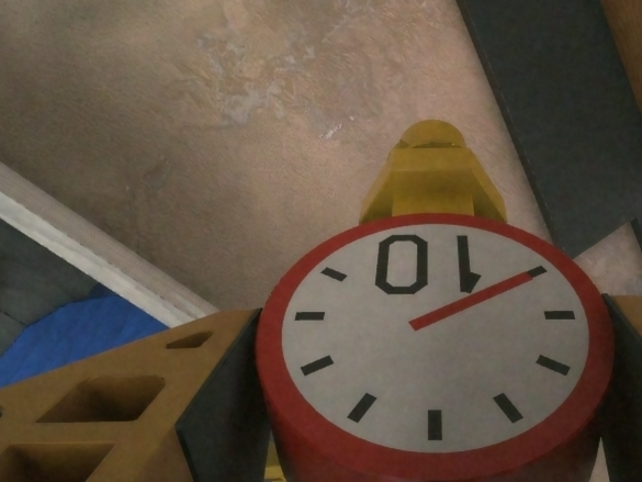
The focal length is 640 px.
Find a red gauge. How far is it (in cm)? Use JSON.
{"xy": [521, 378], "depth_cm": 7.8}
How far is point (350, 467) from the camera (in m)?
0.069
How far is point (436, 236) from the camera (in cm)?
10.1
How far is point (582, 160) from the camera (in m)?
0.351
